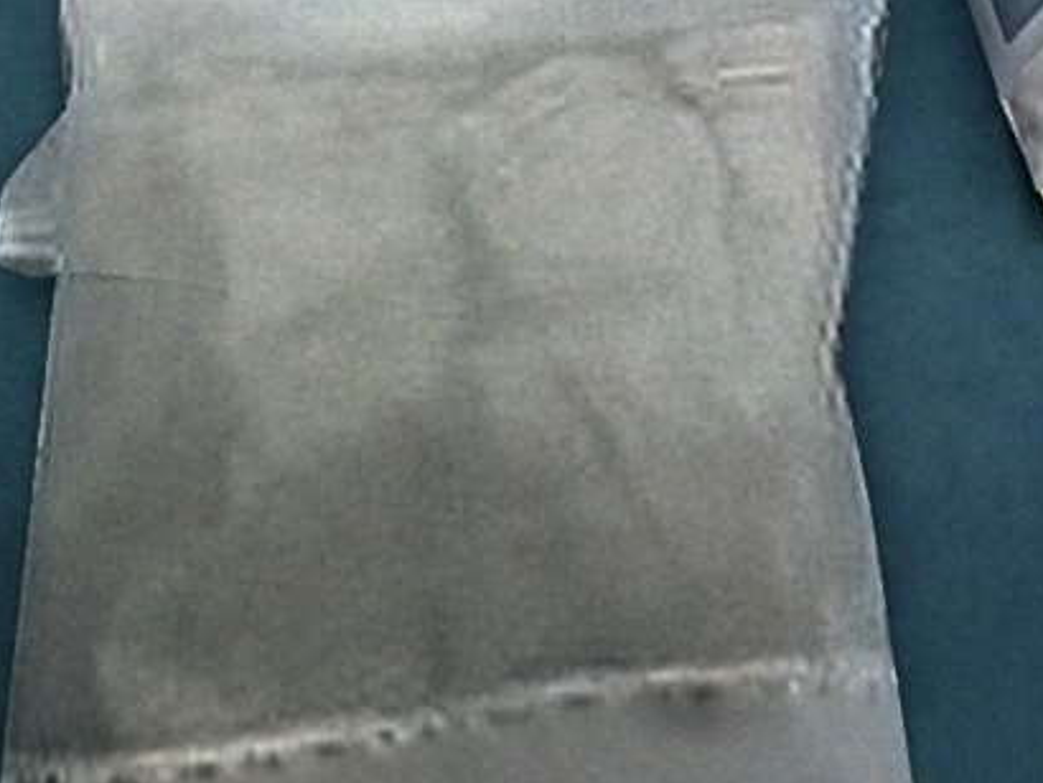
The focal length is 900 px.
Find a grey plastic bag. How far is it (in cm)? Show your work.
Location: (568, 374)
Edge pixels: (41, 413), (846, 398)
Apparent span = √((846 - 41)² + (413 - 398)²) = 805 px
Actual span ≈ 17.4 cm
Depth = focal length × actual span / apparent span = 900 × 17.4 / 805 = 19.5 cm
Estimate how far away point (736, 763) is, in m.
0.172
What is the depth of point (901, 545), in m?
0.192
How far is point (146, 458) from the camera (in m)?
0.186
